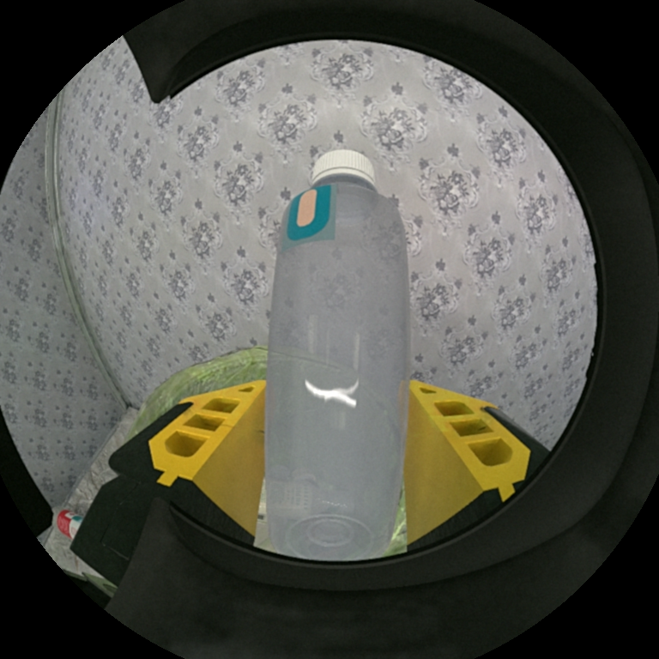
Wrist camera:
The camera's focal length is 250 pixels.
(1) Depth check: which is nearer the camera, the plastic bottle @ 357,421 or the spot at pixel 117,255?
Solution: The plastic bottle @ 357,421, it seems.
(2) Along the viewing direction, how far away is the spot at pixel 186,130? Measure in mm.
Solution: Around 197 mm.
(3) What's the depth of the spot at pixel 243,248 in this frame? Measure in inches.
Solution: Estimated at 10.7 in.
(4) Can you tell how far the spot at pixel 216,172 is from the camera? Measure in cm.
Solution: About 22.6 cm.
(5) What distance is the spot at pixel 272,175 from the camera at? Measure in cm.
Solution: Somewhere near 22.4 cm.
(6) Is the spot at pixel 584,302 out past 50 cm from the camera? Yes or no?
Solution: No
